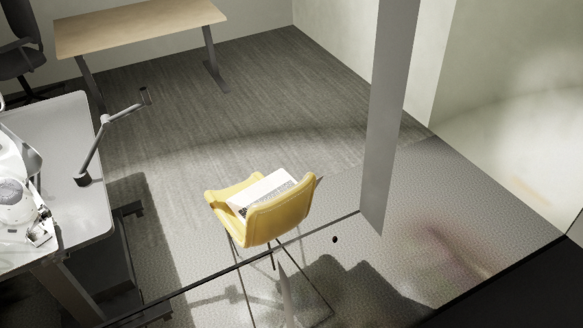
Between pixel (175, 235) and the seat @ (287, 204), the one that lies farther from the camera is pixel (175, 235).
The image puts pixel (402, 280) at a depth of 214 cm.
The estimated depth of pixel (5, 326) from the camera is 208 cm.
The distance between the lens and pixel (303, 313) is 203 cm.
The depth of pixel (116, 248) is 216 cm.
